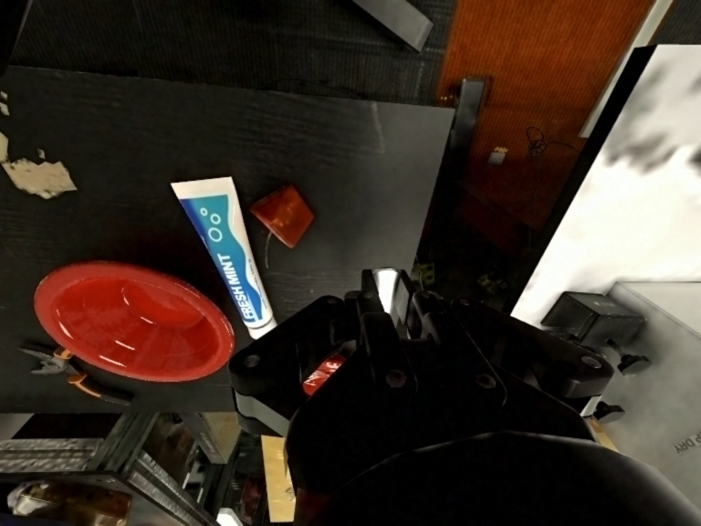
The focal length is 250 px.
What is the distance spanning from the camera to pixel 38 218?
0.233m

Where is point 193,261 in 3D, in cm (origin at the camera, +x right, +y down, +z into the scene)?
(-17.0, -0.1, 26.8)

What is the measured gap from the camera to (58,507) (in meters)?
0.392

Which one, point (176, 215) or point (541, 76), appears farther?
point (541, 76)

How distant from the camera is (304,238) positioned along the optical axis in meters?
0.258

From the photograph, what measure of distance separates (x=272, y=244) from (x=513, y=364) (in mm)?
225

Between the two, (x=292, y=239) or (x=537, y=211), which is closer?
(x=292, y=239)

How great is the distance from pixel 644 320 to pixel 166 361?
2.285ft

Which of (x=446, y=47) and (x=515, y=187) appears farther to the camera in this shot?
(x=515, y=187)

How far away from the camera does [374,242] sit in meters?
0.264

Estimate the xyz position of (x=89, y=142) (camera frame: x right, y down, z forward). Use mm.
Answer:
(-210, -97, 199)

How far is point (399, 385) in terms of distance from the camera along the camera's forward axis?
6.8 cm

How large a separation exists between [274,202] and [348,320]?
0.496 feet

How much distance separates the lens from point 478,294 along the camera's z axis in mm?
1321

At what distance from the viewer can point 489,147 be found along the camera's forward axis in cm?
89.8

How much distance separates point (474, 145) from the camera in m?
0.892

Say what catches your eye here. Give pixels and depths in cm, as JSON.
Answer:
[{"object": "toothpaste tube", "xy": [249, 293], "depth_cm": 25.7}, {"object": "orange handled pliers", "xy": [63, 362], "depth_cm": 33.6}, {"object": "orange red block", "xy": [294, 216], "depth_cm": 22.1}, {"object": "red bowl", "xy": [105, 321], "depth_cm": 28.0}]

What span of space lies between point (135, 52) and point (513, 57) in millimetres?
1112
